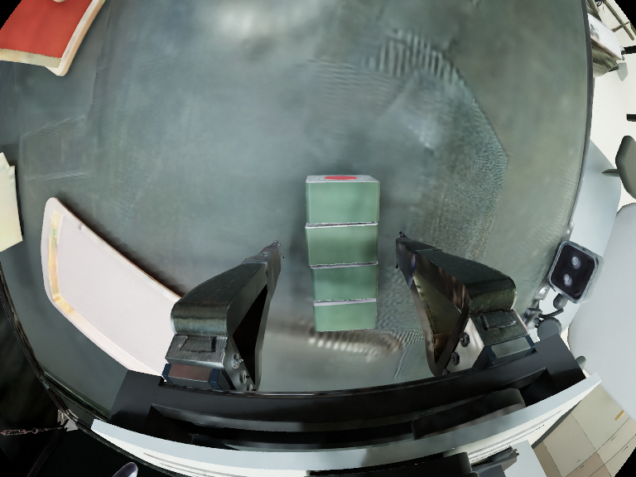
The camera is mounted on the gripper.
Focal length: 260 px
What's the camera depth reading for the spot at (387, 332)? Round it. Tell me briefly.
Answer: It's about 20 centimeters away.
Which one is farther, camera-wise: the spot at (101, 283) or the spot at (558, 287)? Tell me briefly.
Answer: The spot at (101, 283).
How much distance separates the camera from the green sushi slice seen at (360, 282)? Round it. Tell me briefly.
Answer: Looks like 14 centimeters.
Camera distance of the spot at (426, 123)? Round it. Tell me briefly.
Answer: Approximately 15 centimeters.
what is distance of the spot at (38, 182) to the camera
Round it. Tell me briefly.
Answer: The camera is 16 centimeters from the spot at (38, 182).
